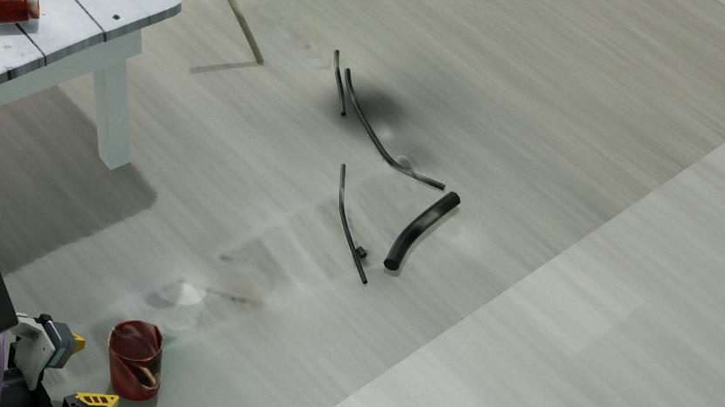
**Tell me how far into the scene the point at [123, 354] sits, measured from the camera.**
1.64 m

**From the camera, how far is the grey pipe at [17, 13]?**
1.65 m

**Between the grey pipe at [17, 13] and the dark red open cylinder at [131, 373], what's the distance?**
0.49 m

